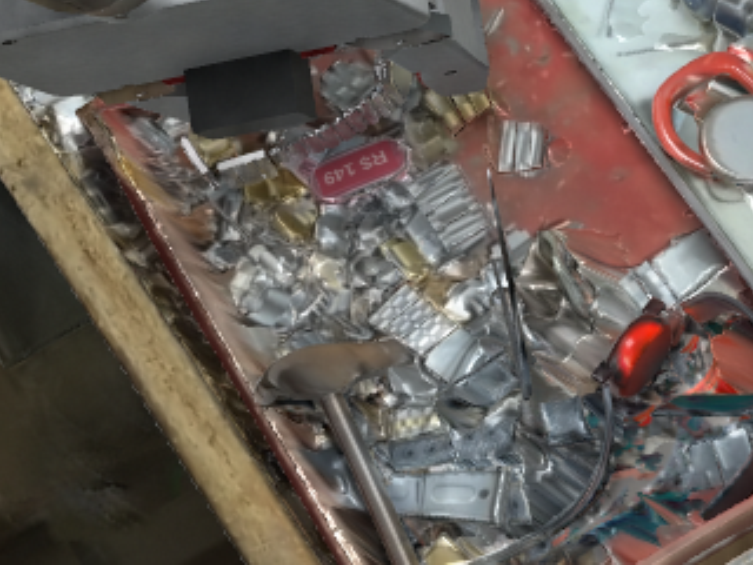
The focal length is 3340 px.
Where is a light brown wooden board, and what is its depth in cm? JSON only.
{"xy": [243, 483], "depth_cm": 131.5}
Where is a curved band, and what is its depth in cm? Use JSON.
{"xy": [617, 375], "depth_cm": 127.4}
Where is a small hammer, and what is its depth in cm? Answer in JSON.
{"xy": [304, 375], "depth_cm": 130.0}
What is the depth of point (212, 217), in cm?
136.9
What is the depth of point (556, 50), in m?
1.36
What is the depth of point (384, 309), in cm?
133.0
